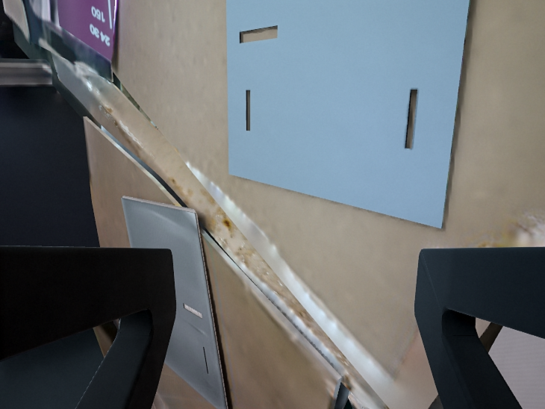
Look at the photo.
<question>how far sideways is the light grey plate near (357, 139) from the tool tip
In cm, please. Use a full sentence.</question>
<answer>Measured sideways from the fingers, the position of the light grey plate near (357, 139) is 3.9 cm to the right.</answer>
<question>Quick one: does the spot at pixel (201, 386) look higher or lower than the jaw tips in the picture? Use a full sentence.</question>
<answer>The spot at pixel (201, 386) is lower in the picture.</answer>
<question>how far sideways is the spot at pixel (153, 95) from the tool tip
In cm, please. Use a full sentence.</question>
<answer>Measured sideways from the fingers, the position of the spot at pixel (153, 95) is 14.0 cm to the left.</answer>
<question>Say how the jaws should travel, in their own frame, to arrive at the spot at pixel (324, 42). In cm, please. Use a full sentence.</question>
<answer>The TCP reaches the spot at pixel (324, 42) after a tool-frame translation of 2.1 cm to the right, 6.3 cm up and 19.3 cm forward.</answer>
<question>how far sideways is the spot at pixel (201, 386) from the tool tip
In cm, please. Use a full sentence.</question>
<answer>Measured sideways from the fingers, the position of the spot at pixel (201, 386) is 9.3 cm to the left.</answer>
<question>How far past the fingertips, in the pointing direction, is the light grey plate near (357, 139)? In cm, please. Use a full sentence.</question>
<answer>The along-axis distance from the fingertips to the light grey plate near (357, 139) works out to 17.0 cm.</answer>
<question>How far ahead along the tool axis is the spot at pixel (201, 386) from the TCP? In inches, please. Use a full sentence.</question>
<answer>The axial distance from the jaws to the spot at pixel (201, 386) is 12.3 in.</answer>
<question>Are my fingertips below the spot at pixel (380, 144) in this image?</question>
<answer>Yes.</answer>
